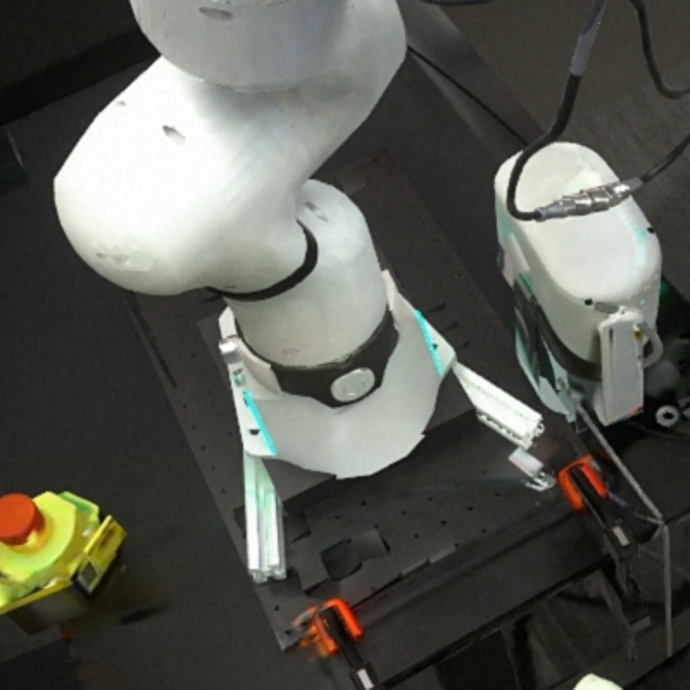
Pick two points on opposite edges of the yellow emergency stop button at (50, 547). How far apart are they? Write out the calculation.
True size ~ 10.6 cm
Edges: (3, 613), (84, 500)
Size in pixels = sqrt((84 - 3)**2 + (613 - 500)**2) = 139 px
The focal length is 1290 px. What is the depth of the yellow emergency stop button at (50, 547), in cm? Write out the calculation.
Distance from the camera = focal length * true size / size in pixels = 1290 * 10.6 / 139 = 98.4 cm
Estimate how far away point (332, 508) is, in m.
1.07
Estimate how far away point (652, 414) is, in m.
1.10
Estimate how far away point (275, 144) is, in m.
0.74
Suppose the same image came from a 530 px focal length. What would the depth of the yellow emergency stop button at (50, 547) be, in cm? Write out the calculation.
Distance from the camera = focal length * true size / size in pixels = 530 * 10.6 / 139 = 40.4 cm
